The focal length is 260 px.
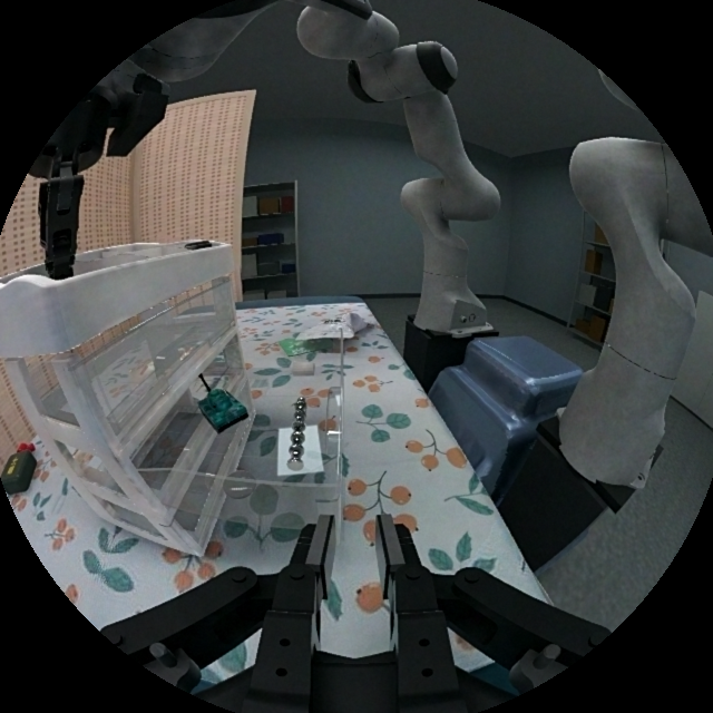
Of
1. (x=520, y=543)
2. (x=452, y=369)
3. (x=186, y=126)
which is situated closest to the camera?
(x=520, y=543)

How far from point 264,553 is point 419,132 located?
69.8 centimetres

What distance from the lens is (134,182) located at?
63.2 cm

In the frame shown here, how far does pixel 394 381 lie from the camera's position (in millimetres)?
415

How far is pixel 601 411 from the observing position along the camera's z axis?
7.53 inches

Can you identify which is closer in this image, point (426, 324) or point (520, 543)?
point (520, 543)

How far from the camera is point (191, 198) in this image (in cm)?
77.2

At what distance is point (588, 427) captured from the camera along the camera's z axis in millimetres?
206

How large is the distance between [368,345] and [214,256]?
389 mm

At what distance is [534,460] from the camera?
281 millimetres

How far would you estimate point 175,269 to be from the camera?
0.138 meters

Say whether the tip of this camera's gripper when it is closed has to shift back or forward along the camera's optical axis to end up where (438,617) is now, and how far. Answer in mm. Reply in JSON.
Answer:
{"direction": "back", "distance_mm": 59}

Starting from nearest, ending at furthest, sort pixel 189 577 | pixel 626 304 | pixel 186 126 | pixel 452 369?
pixel 189 577 < pixel 626 304 < pixel 452 369 < pixel 186 126

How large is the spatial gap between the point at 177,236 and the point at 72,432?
107.8 centimetres

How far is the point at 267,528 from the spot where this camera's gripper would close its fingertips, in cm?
13.4

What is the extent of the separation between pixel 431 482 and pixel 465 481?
0.036 metres

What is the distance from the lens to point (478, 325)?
632mm

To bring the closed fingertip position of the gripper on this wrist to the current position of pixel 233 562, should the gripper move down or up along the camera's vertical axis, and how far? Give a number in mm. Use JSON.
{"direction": "down", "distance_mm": 85}

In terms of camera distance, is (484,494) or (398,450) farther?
(398,450)

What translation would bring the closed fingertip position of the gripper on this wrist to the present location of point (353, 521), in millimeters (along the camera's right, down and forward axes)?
(-2, 62, 98)

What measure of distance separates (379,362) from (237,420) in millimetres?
313

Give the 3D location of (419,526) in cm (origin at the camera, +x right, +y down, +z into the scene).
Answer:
(5.5, 14.8, 18.8)

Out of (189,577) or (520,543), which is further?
(520,543)

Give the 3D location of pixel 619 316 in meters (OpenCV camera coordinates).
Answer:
(0.276, -0.041, 0.169)

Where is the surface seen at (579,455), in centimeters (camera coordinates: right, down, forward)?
(26.2, 11.6, 20.9)

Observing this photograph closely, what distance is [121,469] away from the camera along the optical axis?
0.094m

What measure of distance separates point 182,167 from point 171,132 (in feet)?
0.691
